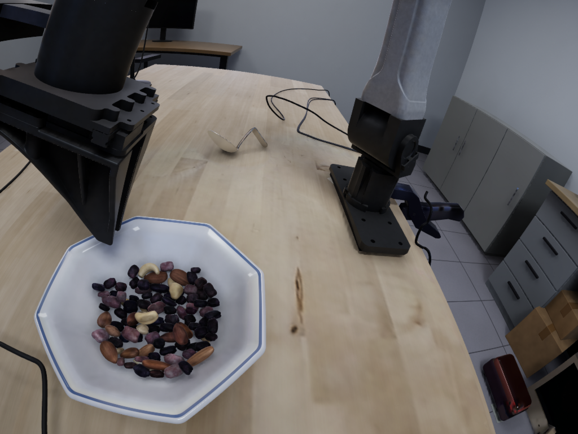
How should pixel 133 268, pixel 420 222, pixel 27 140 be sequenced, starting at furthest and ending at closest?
pixel 420 222
pixel 133 268
pixel 27 140

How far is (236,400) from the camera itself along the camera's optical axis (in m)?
0.174

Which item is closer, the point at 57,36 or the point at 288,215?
the point at 57,36

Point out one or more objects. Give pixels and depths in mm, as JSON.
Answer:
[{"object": "dark red rounded box", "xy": [504, 381], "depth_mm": 823}, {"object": "silver spoon", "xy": [216, 139], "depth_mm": 436}]

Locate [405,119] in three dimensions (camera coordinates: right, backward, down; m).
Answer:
(0.124, -0.274, -0.104)

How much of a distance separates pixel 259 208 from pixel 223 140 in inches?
5.80

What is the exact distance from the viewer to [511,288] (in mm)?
1225

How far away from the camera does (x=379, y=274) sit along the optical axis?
0.308 m

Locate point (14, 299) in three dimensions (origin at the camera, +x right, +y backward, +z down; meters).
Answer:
(-0.259, -0.171, 0.078)

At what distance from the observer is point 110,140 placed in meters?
0.113

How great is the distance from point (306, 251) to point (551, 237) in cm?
150.1

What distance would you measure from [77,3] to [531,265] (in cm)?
178.7

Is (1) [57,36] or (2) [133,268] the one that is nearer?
(1) [57,36]

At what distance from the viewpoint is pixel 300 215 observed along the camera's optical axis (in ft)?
1.202

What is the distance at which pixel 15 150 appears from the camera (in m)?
0.349

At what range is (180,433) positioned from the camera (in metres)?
0.144

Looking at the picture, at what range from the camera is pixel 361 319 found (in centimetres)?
25.5

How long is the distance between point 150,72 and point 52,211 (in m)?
0.860
